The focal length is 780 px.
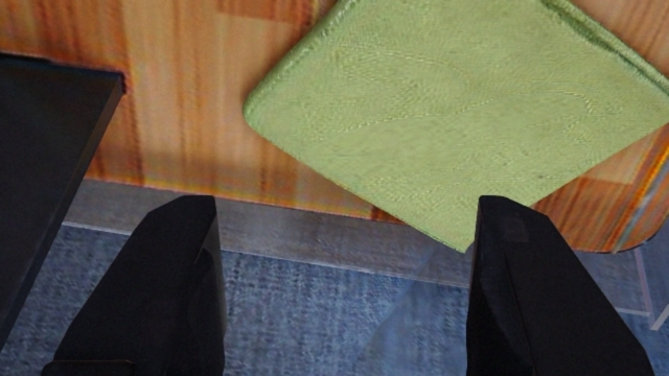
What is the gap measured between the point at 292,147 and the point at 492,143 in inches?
2.77

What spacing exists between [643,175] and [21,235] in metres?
0.211

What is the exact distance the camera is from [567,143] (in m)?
0.264

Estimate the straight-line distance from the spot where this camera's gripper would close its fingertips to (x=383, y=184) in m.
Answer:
0.157

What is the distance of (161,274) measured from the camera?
0.111 metres

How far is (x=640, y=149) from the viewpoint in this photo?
0.900ft

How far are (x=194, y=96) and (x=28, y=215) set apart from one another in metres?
0.077

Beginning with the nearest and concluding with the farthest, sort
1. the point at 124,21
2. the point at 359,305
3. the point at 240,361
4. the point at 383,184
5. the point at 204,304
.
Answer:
the point at 204,304, the point at 124,21, the point at 383,184, the point at 240,361, the point at 359,305

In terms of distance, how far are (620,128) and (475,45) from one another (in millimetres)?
59

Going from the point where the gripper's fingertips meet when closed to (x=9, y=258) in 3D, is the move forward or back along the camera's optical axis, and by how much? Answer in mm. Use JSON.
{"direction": "forward", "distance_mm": 80}

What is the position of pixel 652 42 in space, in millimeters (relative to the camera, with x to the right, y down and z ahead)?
(98, -45, 241)

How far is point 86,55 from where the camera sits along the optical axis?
10.56 inches

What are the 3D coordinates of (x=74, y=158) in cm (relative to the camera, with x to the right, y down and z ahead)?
(-8.0, -0.9, 24.1)

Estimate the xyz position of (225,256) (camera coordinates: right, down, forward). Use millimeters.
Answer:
(-53, 33, 378)

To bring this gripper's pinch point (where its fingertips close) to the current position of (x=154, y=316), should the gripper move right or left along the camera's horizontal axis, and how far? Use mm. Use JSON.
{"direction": "left", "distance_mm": 26}

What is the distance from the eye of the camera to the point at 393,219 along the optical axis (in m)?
0.316

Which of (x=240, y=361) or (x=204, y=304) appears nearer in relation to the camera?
(x=204, y=304)

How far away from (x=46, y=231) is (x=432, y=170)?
0.132 metres

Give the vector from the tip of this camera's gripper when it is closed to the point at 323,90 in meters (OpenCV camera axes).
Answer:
(-0.005, -0.043, 0.125)

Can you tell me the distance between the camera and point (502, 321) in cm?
10.5

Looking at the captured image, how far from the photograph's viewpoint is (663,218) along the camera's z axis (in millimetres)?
299

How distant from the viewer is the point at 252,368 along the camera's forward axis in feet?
1.115

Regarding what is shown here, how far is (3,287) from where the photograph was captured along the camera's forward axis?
206 mm

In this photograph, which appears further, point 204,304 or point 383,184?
point 383,184

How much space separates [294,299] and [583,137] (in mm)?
161

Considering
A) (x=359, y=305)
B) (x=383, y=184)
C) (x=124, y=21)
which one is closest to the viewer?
(x=124, y=21)

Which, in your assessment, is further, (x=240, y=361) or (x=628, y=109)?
(x=240, y=361)
